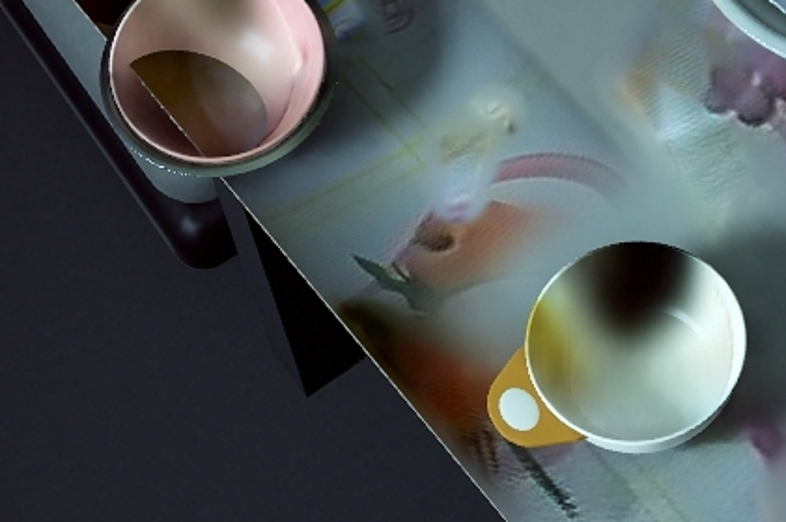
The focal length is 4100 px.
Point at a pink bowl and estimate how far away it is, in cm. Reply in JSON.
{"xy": [279, 40], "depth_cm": 211.1}
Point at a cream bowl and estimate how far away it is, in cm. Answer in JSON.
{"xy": [641, 327], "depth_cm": 204.9}
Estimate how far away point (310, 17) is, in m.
2.08
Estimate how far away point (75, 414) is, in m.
2.92
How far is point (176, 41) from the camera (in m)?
2.11
